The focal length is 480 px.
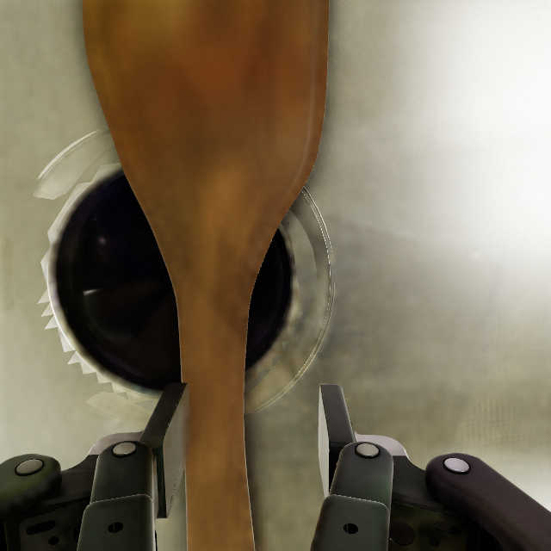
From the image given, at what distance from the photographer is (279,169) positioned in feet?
0.522

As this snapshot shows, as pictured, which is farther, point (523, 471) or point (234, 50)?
point (523, 471)

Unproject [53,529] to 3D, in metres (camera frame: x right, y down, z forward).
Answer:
(-0.046, 0.053, 0.101)

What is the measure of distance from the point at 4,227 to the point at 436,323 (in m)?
0.157

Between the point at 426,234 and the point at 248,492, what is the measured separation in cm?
11.7

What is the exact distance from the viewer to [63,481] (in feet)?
0.350

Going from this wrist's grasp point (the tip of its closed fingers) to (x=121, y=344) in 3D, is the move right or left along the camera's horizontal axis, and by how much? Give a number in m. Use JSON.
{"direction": "left", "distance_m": 0.055}

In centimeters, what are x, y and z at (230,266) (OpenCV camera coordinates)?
(-1.5, -0.3, 16.3)

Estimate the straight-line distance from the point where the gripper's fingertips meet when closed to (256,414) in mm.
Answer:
30

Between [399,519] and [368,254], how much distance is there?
9.3cm

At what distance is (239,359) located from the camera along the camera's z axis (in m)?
0.169

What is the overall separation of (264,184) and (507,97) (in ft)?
0.284

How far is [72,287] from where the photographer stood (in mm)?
183

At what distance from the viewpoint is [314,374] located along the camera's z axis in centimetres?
18.3

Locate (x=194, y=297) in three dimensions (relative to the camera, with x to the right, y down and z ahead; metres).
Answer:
(-0.028, 0.007, 0.165)

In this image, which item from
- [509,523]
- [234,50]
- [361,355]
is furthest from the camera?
[361,355]

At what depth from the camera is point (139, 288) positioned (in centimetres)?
19.4

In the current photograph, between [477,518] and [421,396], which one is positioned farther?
[421,396]

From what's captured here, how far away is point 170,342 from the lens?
0.640ft

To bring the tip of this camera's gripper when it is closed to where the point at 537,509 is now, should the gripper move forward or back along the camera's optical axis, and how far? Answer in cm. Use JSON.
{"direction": "back", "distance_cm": 6.8}

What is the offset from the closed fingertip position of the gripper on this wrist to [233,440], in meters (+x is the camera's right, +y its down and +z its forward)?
(-0.009, 0.016, 0.018)

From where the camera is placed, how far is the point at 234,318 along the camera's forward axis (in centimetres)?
16.6

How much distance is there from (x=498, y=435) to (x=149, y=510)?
151 millimetres

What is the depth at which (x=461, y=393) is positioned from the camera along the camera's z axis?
184mm

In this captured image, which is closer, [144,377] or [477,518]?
[477,518]

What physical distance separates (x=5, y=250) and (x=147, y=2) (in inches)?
3.76

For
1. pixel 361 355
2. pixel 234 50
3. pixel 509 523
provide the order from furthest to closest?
1. pixel 361 355
2. pixel 234 50
3. pixel 509 523
